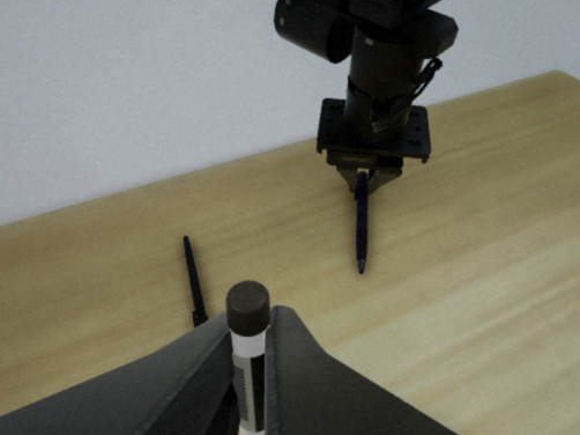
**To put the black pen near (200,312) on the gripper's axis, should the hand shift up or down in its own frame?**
down

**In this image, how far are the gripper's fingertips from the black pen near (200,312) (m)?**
roughly 0.267 m

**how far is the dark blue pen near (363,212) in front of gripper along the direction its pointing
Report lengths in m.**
roughly 0.315 m

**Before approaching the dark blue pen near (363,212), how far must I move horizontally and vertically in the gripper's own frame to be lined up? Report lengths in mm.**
right 86 mm, down 78 mm

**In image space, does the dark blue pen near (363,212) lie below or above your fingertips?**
above

